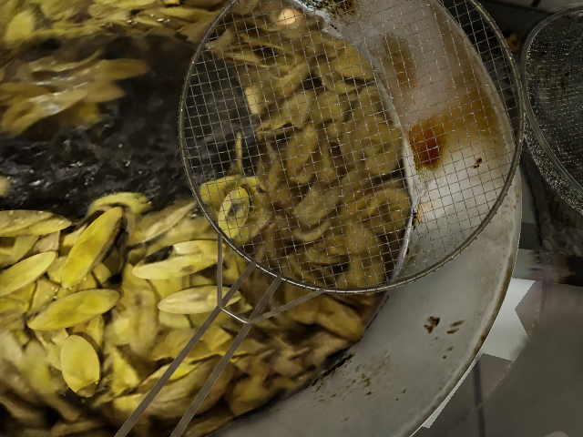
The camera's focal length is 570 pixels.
distance from camera to the banana chip at [155, 263]: 41 cm.
distance from camera to the wire strainer at [566, 12]: 70 cm.
nearer to lens (the surface at [218, 291] / the surface at [520, 309]): The surface at [218, 291].
closer to camera (the surface at [420, 395] vs the surface at [349, 348]): The surface at [420, 395].
the banana chip at [155, 263] → the wire strainer at [566, 12] length: 59 cm.
the surface at [489, 299] range from camera: 39 cm.
viewer distance to the surface at [122, 378]: 37 cm.
line length the surface at [420, 395] to the surface at [520, 309]: 34 cm.
